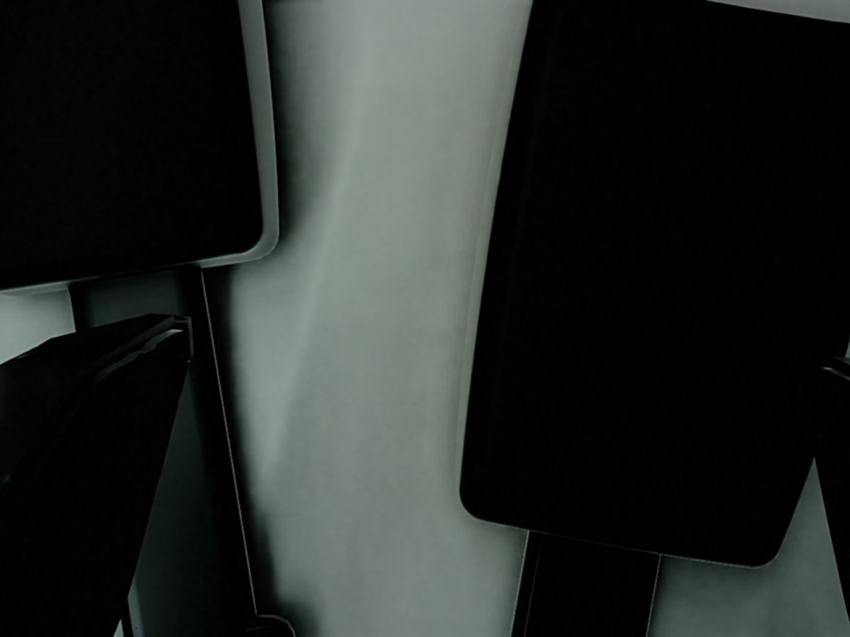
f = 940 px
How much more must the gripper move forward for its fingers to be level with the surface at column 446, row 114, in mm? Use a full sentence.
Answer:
The approach depth from the fingertips to the surface at column 446, row 114 is about 54 mm.
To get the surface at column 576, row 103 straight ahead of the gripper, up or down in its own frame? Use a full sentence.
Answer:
For pointing at the surface at column 576, row 103, the required vertical shift in the tool frame is up.
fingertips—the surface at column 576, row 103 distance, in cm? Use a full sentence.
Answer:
The surface at column 576, row 103 is located 3 cm from the end effector's fingertips.
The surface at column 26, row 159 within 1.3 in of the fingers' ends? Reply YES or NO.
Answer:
NO
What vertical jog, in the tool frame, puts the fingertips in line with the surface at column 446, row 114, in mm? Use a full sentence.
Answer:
For the arm to point straight at the surface at column 446, row 114, its up/down shift in the end effector's frame is 10 mm up.
